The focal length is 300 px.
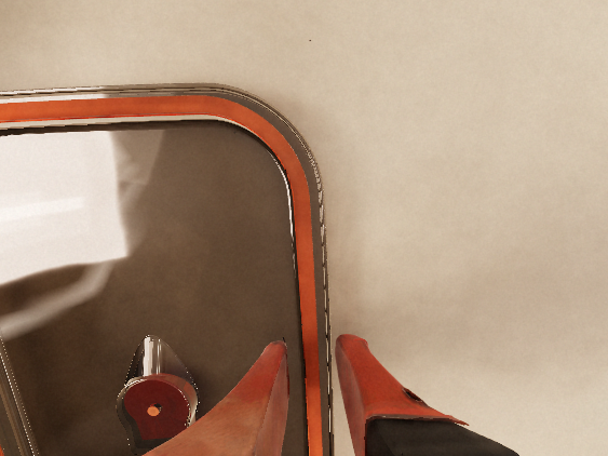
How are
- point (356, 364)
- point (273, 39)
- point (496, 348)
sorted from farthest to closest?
1. point (496, 348)
2. point (273, 39)
3. point (356, 364)

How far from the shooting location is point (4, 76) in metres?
0.114

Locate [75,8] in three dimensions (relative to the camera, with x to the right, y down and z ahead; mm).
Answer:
(-79, -76, 109)

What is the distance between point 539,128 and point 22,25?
19.3cm

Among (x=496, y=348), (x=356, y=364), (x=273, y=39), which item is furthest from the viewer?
(x=496, y=348)

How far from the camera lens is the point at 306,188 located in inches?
4.08

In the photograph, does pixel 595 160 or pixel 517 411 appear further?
pixel 517 411

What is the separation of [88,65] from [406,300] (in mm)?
154

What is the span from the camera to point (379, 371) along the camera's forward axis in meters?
0.081

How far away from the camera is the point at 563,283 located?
0.410 ft

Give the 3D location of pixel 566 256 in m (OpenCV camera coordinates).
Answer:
(0.113, 0.013, 0.122)

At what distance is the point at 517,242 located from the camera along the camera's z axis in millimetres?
122

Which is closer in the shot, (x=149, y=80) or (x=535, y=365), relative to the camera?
(x=149, y=80)

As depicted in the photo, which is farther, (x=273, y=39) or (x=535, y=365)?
(x=535, y=365)

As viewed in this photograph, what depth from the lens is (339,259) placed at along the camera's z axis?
0.125 meters

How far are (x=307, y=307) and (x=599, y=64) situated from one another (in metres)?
0.141

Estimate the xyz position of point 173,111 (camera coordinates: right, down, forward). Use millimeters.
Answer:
(-42, -37, 99)

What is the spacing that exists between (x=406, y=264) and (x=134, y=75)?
12.8cm

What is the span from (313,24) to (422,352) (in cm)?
14.2

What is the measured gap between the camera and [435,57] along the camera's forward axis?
0.357 ft

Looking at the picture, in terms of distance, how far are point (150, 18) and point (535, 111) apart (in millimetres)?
145

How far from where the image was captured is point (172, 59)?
111 mm

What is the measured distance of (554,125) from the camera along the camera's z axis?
0.368 feet
